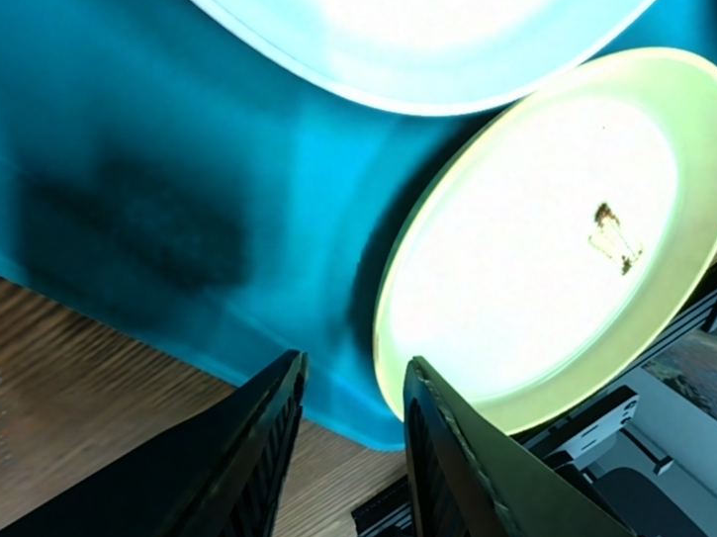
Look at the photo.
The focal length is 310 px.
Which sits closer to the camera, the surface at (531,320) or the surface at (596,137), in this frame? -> The surface at (596,137).
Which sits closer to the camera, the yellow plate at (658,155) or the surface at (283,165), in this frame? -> The surface at (283,165).
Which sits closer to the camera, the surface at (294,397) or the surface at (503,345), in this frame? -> The surface at (294,397).
